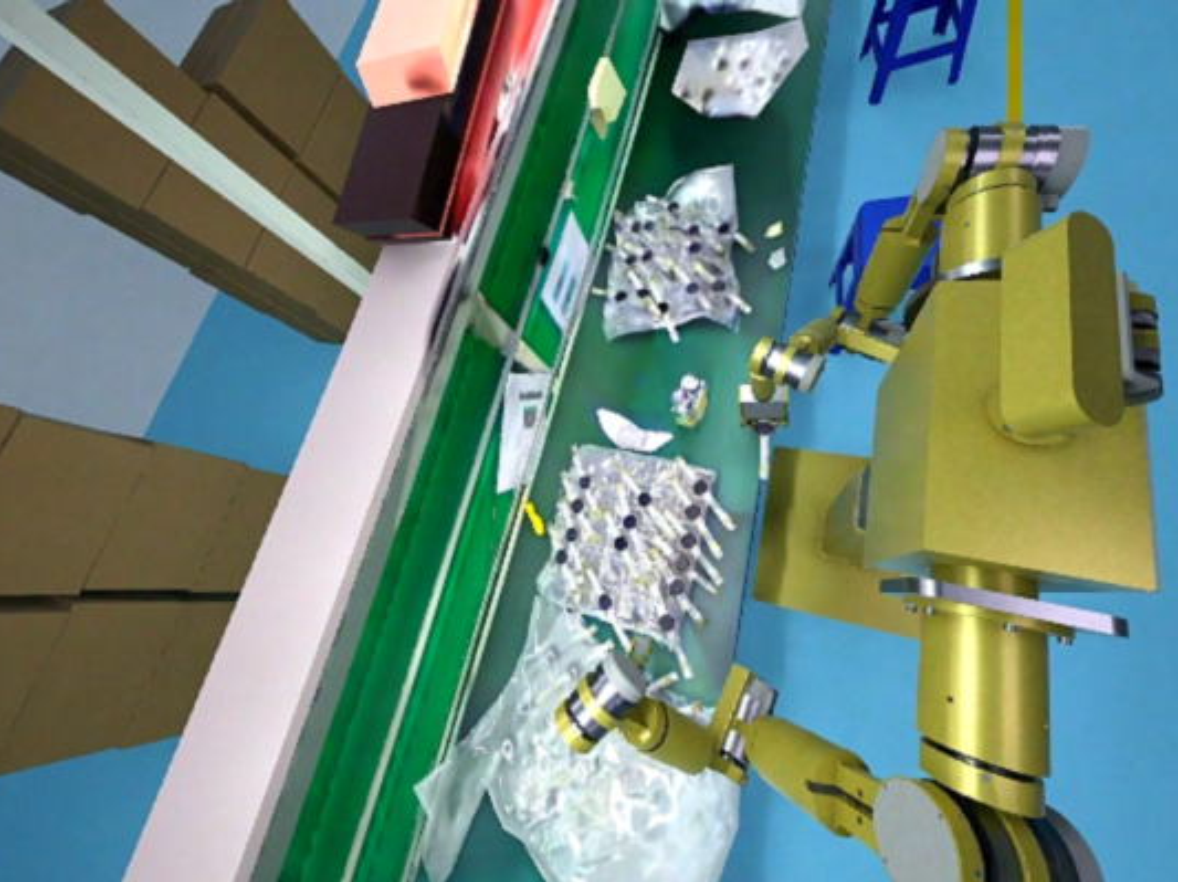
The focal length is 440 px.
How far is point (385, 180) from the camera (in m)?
0.776
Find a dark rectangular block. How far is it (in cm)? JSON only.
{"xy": [407, 162], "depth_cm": 76.6}
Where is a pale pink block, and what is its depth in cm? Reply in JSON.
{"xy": [409, 51], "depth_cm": 74.6}
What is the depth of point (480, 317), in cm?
92.7
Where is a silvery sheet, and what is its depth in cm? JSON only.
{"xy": [630, 611], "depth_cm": 101.6}
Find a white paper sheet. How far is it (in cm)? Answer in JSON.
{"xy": [516, 394], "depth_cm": 107.3}
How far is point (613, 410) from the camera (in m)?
1.209
